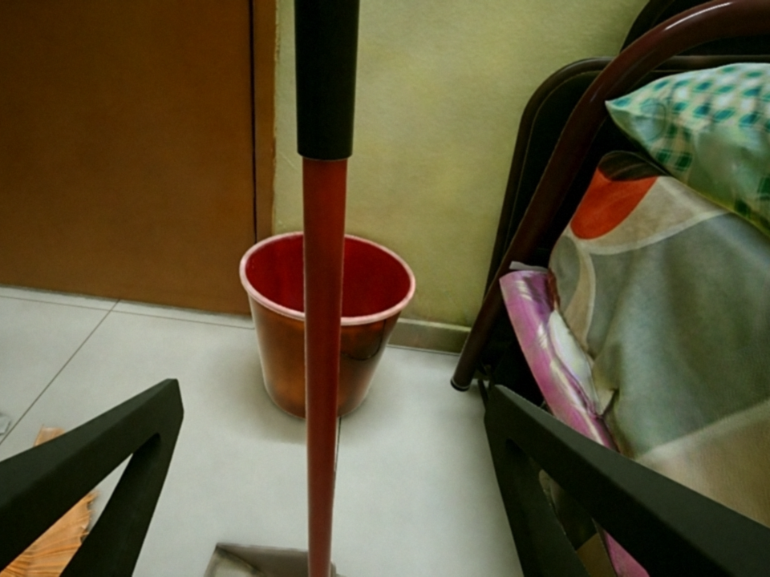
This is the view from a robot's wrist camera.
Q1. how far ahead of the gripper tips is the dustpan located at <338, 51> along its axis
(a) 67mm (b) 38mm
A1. a

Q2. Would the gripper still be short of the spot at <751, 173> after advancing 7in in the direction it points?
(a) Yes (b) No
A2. a

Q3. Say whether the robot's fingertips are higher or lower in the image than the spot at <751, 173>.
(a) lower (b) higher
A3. a

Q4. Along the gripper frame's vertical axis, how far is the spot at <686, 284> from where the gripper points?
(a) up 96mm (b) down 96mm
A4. b

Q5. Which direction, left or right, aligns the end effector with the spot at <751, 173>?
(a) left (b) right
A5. b

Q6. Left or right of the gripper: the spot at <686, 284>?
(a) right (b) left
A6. a

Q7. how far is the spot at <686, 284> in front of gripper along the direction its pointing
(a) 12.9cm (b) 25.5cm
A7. b

